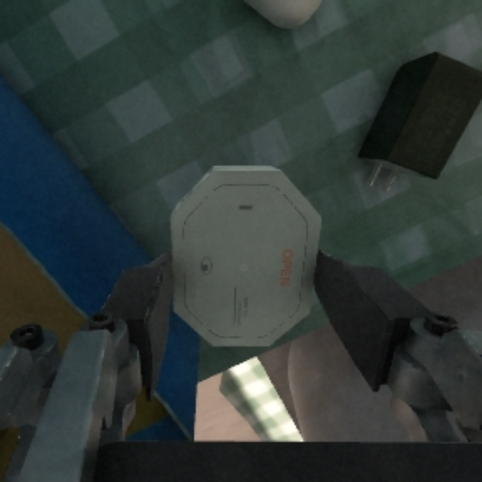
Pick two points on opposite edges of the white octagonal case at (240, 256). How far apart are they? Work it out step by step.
Actual size ≈ 5.2 cm
Edges: (172, 256), (316, 256)
Apparent size = 316 - 172 = 144 px
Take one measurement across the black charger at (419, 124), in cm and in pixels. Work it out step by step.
Actual size ≈ 5.4 cm
Edges: (380, 105), (456, 143)
Apparent size = √((456 - 380)² + (143 - 105)²) = 85 px
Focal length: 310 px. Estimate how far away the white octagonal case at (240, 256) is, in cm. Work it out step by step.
Depth = focal length × actual size / apparent size = 310 × 5.2 / 144 = 11.2 cm
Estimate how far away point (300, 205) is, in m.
0.11
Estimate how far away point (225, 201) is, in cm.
10.6
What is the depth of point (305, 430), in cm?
41.4
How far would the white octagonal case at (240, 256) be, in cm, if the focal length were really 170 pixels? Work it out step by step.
Depth = focal length × actual size / apparent size = 170 × 5.2 / 144 = 6.1 cm
